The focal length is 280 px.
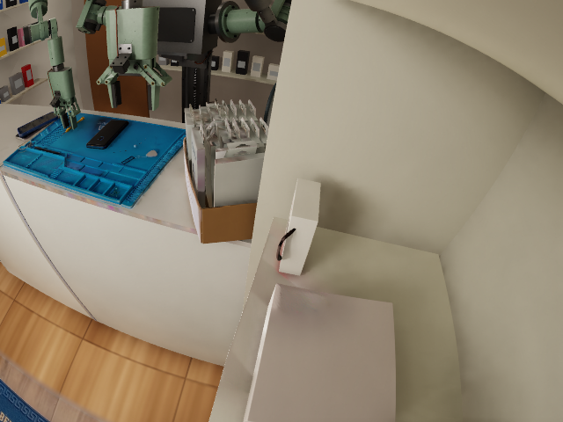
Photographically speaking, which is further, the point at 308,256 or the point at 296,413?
the point at 308,256

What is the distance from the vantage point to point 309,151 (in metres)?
0.362

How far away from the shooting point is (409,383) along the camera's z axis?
0.921 feet

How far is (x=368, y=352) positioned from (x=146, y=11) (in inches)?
21.84

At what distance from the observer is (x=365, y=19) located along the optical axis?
0.240m

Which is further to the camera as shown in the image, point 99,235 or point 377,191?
point 99,235

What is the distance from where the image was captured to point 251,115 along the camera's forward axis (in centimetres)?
54.9

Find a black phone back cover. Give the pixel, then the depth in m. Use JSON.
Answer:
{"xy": [114, 125], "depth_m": 0.761}

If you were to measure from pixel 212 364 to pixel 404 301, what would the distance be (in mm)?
1218

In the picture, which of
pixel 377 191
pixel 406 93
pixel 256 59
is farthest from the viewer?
pixel 256 59

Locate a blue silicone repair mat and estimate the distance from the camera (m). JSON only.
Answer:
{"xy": [76, 158], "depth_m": 0.639}

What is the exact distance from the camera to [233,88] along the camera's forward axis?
2412mm

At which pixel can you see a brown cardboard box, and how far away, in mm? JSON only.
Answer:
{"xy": [215, 220], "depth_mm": 475}

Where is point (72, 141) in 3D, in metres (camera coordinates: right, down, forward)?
(-0.647, -0.216, 0.694)

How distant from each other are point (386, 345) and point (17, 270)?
1.937 meters

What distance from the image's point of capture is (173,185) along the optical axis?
24.81 inches

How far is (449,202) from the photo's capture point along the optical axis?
37.5 cm

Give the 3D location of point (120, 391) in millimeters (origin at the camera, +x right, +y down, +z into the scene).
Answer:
(-788, 887, 1038)

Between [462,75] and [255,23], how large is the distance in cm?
78.4

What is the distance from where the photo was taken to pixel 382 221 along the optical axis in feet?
1.383

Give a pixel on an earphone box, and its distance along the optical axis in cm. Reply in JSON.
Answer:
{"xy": [308, 192], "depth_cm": 33.7}
